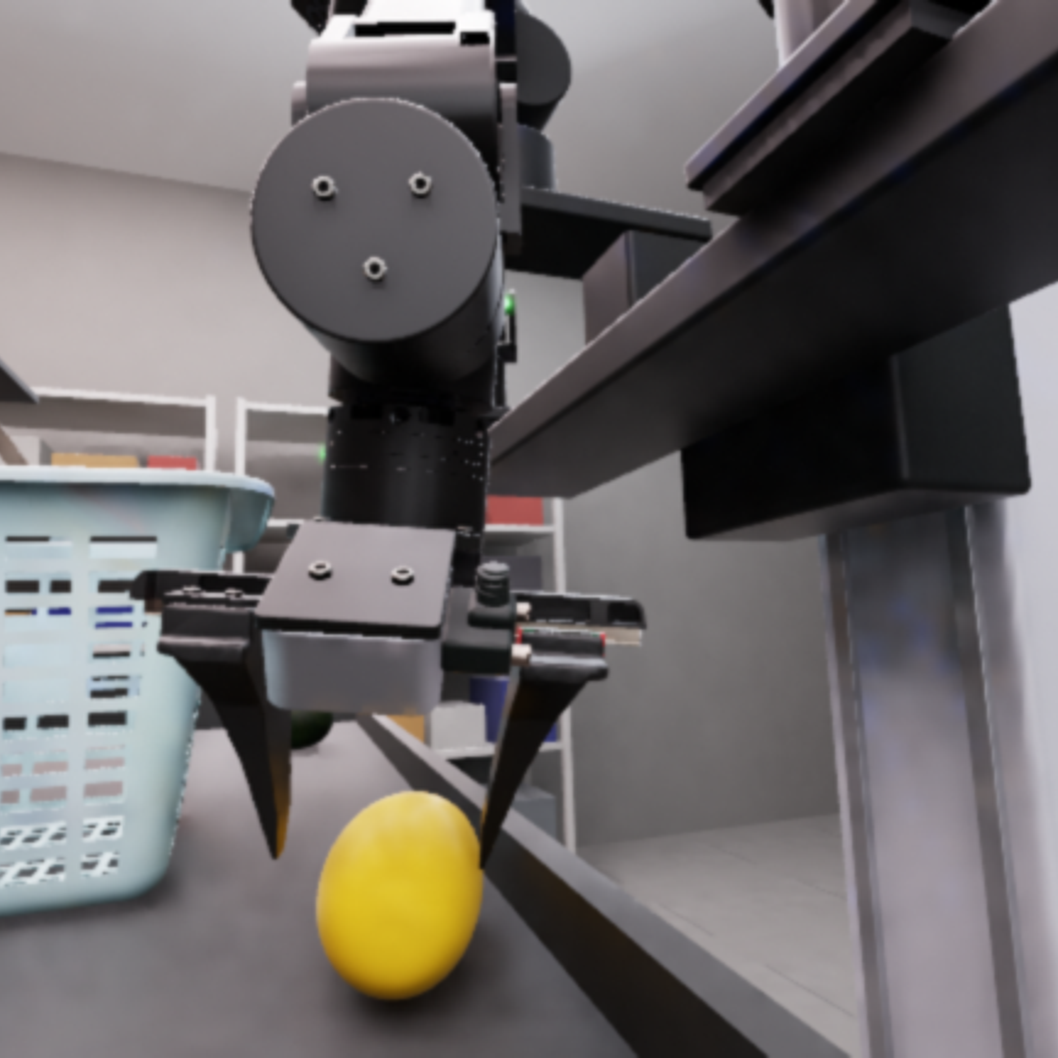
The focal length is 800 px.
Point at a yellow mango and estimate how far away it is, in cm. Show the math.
Pixel: (407, 841)
Endpoints: (318, 895), (482, 895)
Size in pixels = 482 − 318 = 164 px
Physical size ≈ 5.2 cm
Depth = focal length × physical size / size in pixels = 800 × 5.2 / 164 = 25.4 cm
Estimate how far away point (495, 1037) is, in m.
0.230
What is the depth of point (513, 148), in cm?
26.6
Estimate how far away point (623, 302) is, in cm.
49.7
